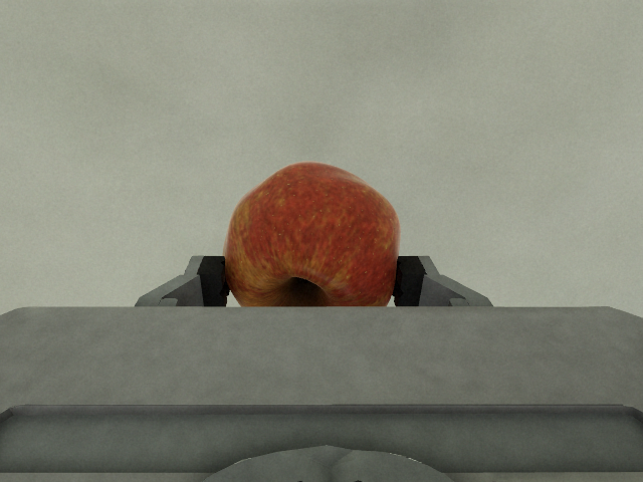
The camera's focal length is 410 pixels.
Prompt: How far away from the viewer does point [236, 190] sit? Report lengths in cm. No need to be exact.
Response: 27 centimetres

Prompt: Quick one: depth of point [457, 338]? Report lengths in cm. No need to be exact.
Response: 11 centimetres

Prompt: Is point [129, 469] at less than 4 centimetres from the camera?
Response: no

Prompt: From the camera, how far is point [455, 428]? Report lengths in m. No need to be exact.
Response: 0.09 metres

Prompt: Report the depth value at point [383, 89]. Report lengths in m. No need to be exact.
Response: 0.23 metres

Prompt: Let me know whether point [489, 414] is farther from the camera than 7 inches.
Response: no

